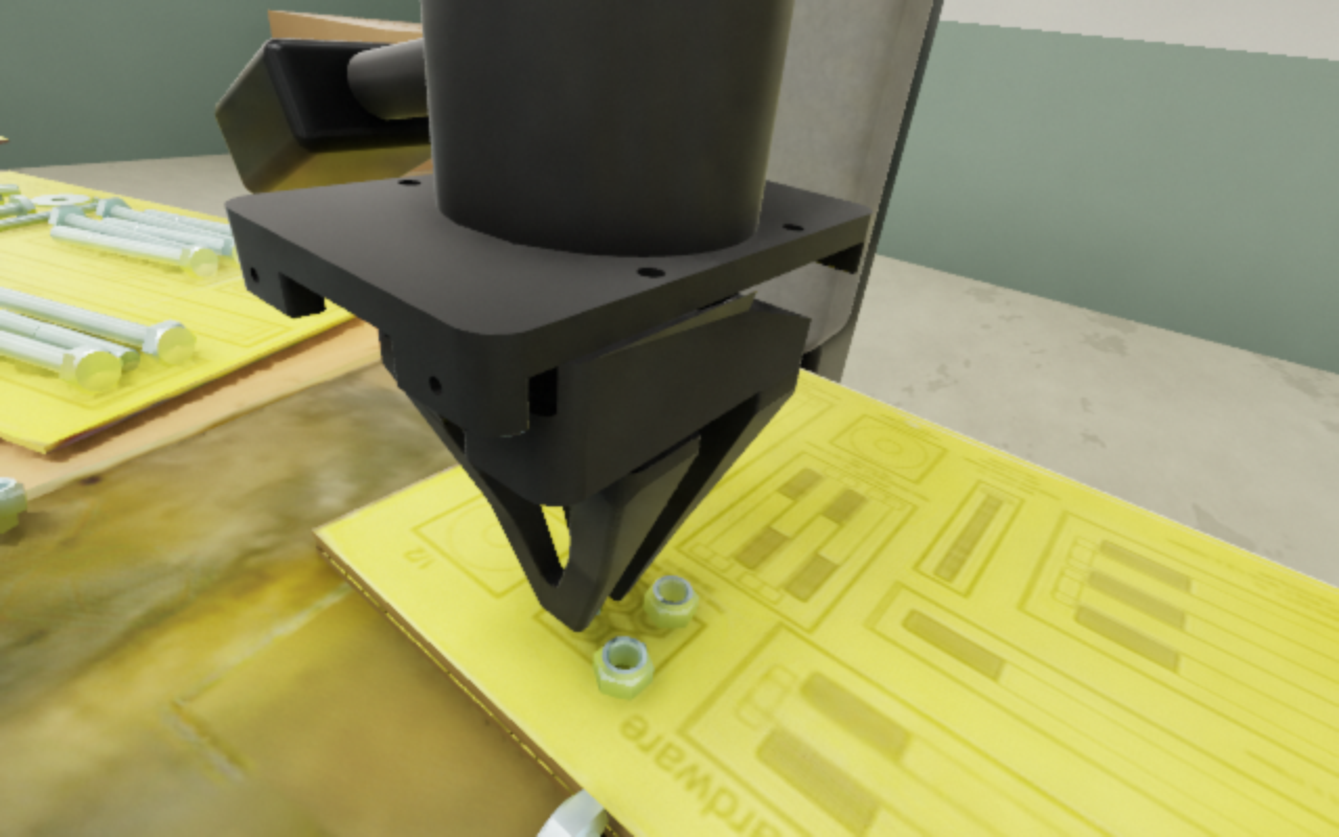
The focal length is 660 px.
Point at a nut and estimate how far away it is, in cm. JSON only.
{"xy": [676, 618], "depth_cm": 17.4}
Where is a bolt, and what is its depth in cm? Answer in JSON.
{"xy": [208, 260], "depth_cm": 34.3}
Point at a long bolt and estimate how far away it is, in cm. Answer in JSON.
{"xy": [172, 348], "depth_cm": 26.0}
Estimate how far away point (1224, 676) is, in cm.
18.4
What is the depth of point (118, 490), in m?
0.214
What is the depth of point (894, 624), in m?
0.187
